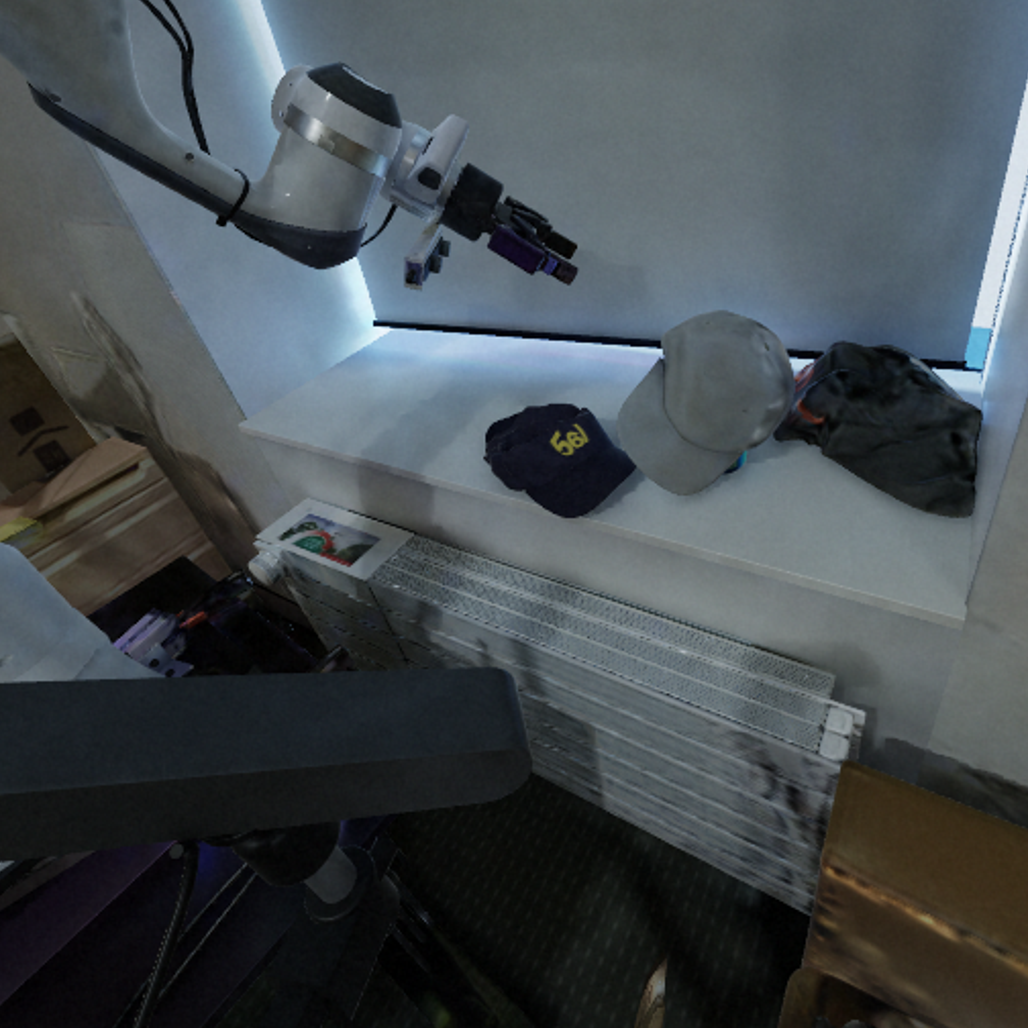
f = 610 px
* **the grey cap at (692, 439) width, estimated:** 16.7 cm
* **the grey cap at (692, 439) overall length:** 23.9 cm
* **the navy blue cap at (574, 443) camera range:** 86.2 cm
